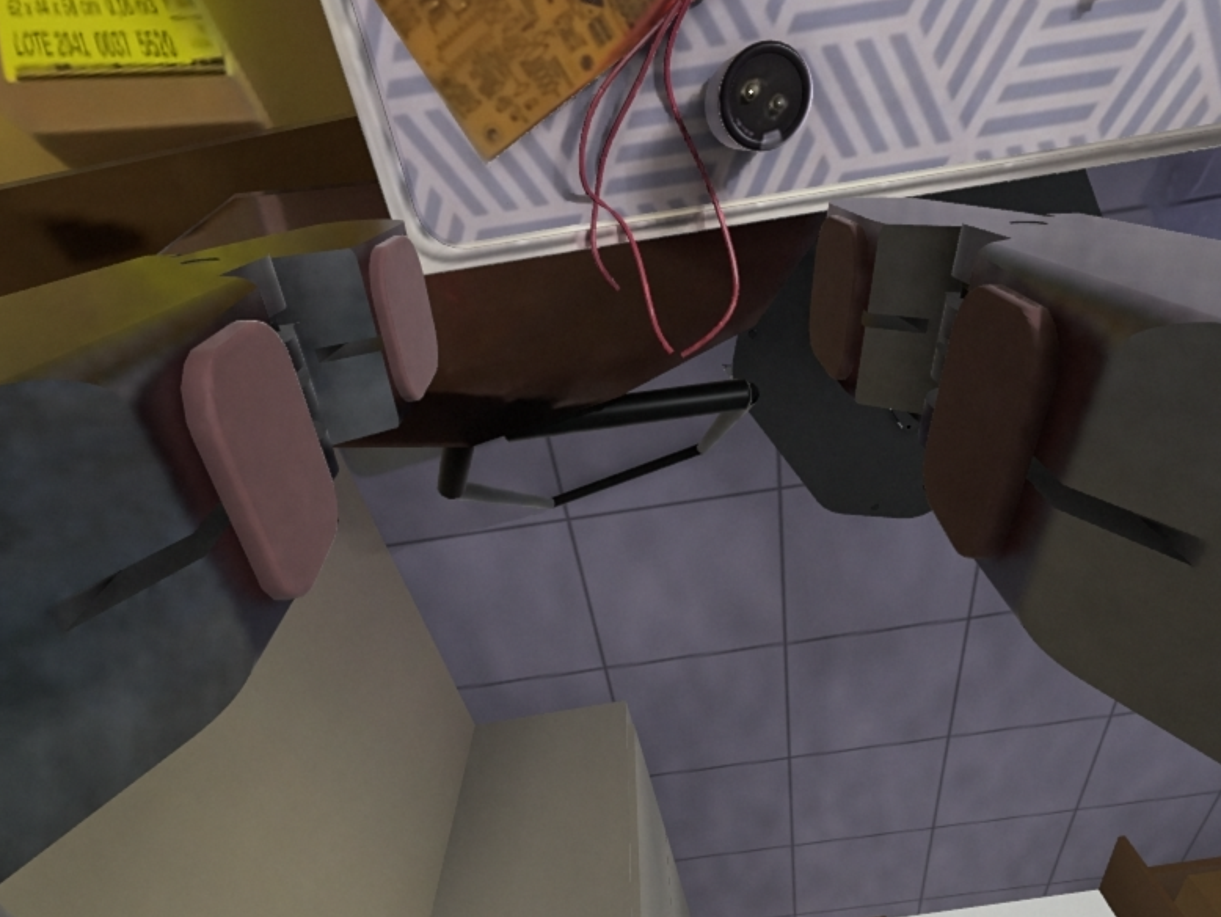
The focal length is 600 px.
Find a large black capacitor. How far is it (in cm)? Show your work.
Position in the image: (771, 91)
Edge pixels: (711, 131), (808, 67)
Span in the image = √((808 − 711)² + (131 − 67)²) = 116 px
True span ≈ 4.4 cm
Depth = focal length × true span ÷ span in the image = 600 × 4.4 ÷ 116 = 22.8 cm
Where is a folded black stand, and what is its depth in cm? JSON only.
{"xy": [728, 398], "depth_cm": 57.5}
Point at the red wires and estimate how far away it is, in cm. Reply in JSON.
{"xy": [581, 170], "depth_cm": 24.9}
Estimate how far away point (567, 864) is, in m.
1.26
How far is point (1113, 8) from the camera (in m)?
0.24
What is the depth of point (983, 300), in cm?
6.8
